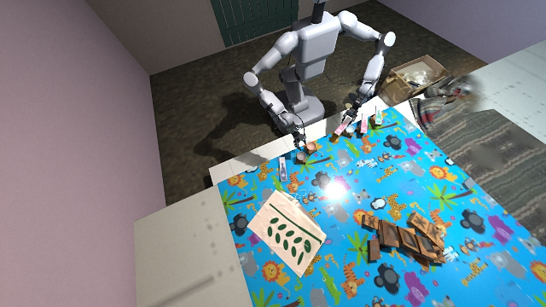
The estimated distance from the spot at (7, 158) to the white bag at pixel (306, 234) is 159.7 centimetres.
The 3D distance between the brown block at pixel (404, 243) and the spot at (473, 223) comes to 55.2 centimetres.
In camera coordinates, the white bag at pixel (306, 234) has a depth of 109.3 centimetres.
